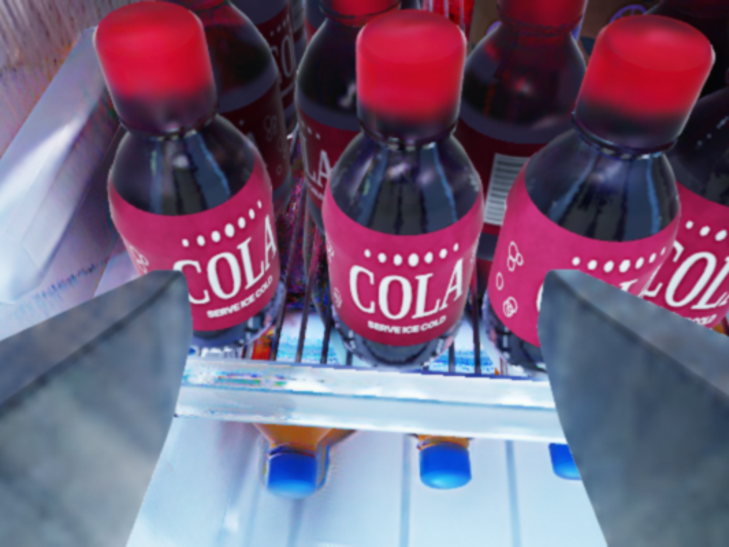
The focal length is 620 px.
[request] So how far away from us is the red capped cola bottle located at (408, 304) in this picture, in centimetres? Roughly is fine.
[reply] 20 centimetres.
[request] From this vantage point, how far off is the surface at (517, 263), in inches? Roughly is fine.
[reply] 8 inches.
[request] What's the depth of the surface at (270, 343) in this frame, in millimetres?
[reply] 398 millimetres.
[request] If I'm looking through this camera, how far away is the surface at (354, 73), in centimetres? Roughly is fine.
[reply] 21 centimetres.
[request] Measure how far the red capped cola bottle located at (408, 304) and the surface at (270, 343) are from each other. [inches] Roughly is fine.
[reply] 9 inches.
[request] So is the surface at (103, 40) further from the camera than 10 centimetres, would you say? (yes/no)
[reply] Yes.
